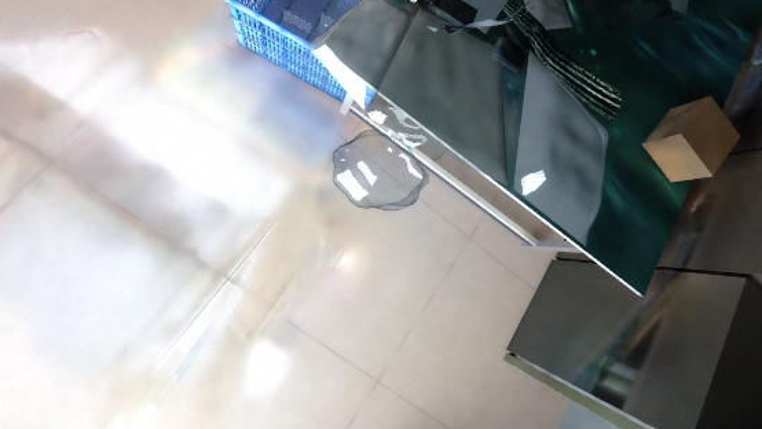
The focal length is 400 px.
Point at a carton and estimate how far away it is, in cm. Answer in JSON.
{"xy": [700, 147], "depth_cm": 144.1}
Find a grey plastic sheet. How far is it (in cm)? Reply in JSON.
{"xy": [366, 50], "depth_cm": 119.6}
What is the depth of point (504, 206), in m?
2.182
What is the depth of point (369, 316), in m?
1.878
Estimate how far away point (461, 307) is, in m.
2.031
